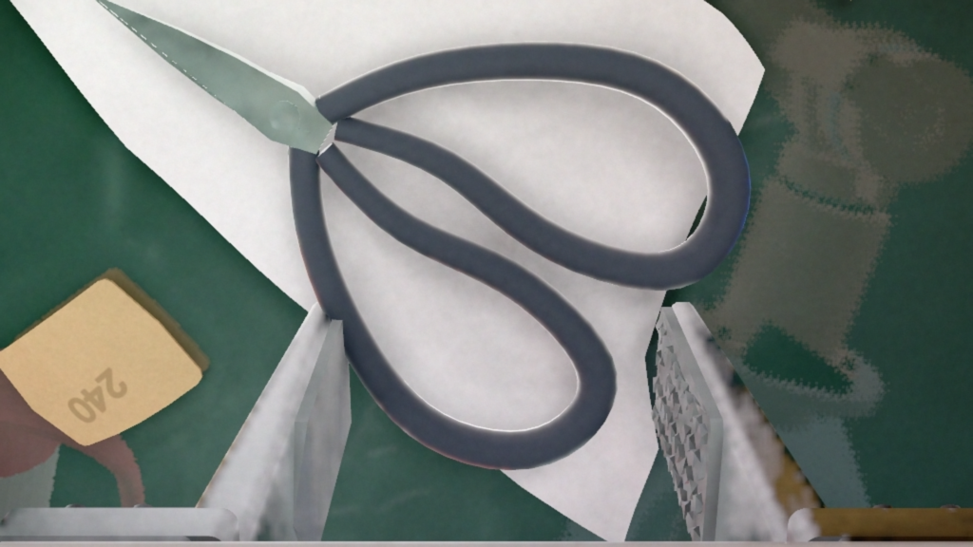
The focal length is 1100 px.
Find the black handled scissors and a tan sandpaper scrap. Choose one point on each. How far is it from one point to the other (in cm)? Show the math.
Black handled scissors: pixel (728, 210), depth ≈ 19.7 cm
Tan sandpaper scrap: pixel (110, 364), depth ≈ 23.0 cm
Offset across the image ≈ 12.6 cm
Depth offset = 23.0 - 19.7 = 3.3 cm
Straight-line distance = √(offset across the image² + depth offset²) = √(12.6² + 3.3²) = 13.0 cm
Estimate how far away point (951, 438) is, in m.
0.243
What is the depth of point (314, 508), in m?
0.171
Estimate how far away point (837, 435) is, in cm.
24.3
